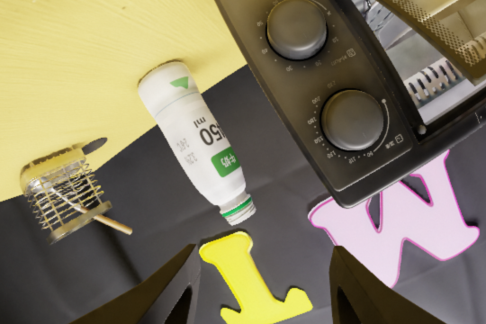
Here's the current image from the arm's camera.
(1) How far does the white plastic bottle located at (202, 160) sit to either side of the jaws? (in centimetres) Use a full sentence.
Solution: Seen from the wrist camera, the white plastic bottle located at (202, 160) is offset from the fingertips by 6 cm left.
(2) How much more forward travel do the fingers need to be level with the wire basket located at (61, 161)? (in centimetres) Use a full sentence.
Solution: Along the tool axis, the wire basket located at (61, 161) sits beyond the tool tip by 22 cm.
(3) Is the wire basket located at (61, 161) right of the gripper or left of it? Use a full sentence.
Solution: The wire basket located at (61, 161) lies to the gripper's left.
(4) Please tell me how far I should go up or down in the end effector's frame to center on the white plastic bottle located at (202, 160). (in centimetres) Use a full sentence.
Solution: In the end effector's frame, the vertical correction needed to align with the white plastic bottle located at (202, 160) is 6 cm down.
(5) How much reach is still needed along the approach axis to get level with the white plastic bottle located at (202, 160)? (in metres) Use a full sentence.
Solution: To be level with the white plastic bottle located at (202, 160), the gripper must still advance 0.20 m.
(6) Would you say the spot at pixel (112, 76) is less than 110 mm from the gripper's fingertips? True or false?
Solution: False
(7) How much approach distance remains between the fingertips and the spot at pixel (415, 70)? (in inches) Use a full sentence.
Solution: Looking down the gripper's axis, the fingertips are behind the spot at pixel (415, 70) by 13 in.
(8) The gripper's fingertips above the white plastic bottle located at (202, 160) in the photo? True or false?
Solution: False.
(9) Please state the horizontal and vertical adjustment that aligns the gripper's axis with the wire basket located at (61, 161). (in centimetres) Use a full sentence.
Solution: The alignment correction needed for the wire basket located at (61, 161) in the tool frame is 27 cm left and 8 cm down.
